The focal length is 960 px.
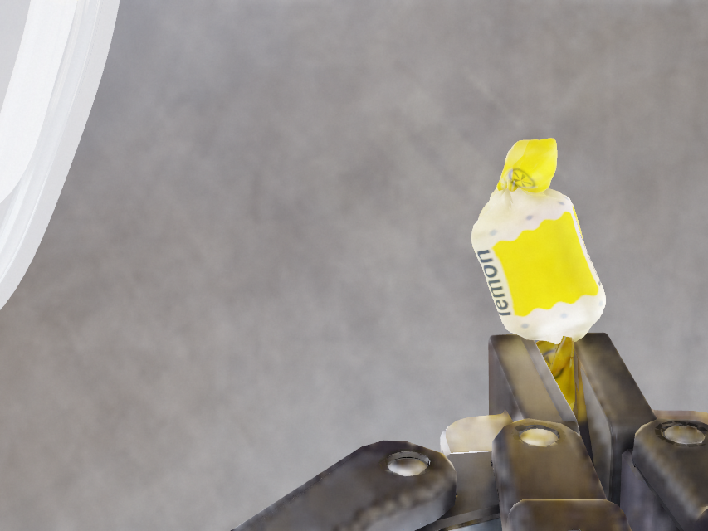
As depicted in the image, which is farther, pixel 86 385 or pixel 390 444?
pixel 86 385

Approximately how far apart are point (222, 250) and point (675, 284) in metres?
0.114

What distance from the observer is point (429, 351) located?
0.249 m

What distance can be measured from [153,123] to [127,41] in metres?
0.020

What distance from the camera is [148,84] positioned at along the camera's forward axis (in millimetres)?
233

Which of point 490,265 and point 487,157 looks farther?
point 487,157

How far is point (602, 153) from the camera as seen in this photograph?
231mm

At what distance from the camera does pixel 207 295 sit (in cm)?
24.9

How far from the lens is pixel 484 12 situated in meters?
0.223

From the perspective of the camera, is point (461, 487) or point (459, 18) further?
point (459, 18)

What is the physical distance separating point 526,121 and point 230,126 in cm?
7.2

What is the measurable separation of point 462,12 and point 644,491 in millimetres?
133

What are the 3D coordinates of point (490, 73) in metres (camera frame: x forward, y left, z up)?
(0.227, -0.032, 0.045)

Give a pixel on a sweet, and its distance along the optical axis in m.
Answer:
(527, 239), 0.150 m

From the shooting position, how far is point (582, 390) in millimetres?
154

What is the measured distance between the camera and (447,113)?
23.1cm

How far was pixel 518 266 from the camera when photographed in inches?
5.97

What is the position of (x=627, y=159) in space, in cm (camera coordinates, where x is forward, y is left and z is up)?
(23.1, -6.6, 2.5)
